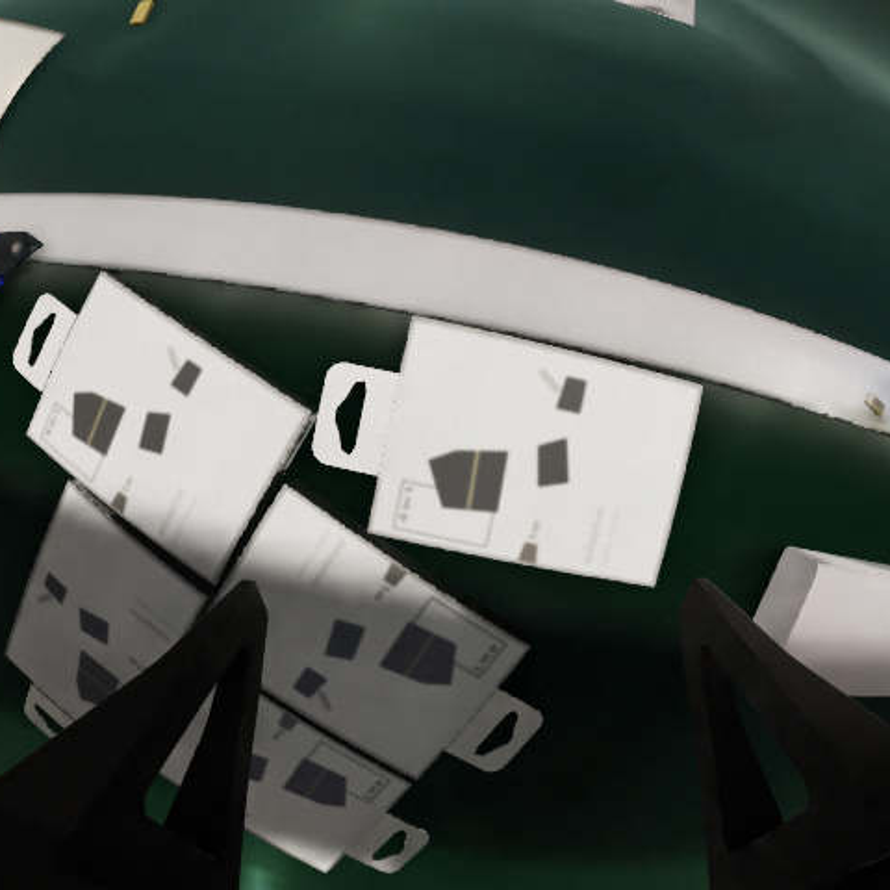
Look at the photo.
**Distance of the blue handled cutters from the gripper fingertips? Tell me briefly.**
That's about 30.4 centimeters.

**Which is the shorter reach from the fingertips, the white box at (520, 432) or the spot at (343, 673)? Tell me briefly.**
That would be the white box at (520, 432).

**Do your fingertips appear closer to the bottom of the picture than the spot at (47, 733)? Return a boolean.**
False.

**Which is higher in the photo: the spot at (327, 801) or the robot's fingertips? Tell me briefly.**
In the photo, the robot's fingertips appear higher than the spot at (327, 801).

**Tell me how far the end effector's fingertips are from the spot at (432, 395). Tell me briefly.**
About 12.5 centimeters.

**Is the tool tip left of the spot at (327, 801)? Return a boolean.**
False

